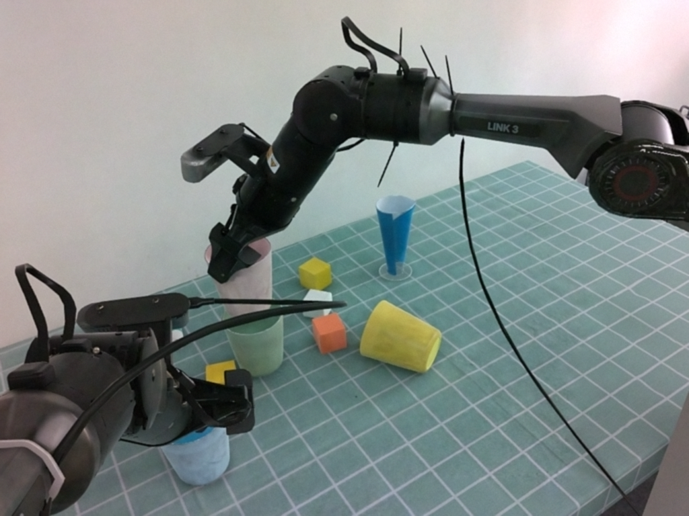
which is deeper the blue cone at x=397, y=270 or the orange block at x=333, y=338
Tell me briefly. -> The blue cone, by depth.
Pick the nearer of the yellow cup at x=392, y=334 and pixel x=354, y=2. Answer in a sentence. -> The yellow cup at x=392, y=334 is closer to the camera.
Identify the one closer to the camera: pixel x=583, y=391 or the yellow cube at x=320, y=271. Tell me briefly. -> Should be pixel x=583, y=391.
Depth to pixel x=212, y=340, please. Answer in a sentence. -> It's 80.4cm away.
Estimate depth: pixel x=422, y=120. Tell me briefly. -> Around 47.3cm.
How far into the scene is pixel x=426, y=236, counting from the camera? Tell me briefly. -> 99.1cm or so.
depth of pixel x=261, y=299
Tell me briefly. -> Somewhere near 47.1cm.
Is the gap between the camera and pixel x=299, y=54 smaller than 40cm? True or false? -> False.
